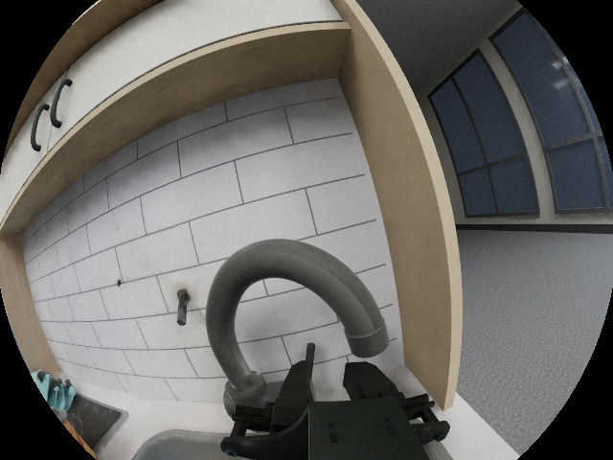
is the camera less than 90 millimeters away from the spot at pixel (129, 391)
No.
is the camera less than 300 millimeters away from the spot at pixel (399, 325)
Yes.
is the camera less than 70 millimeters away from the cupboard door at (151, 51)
No.
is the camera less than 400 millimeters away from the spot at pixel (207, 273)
Yes.
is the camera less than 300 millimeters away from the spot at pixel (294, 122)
Yes.
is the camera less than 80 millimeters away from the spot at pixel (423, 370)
No.
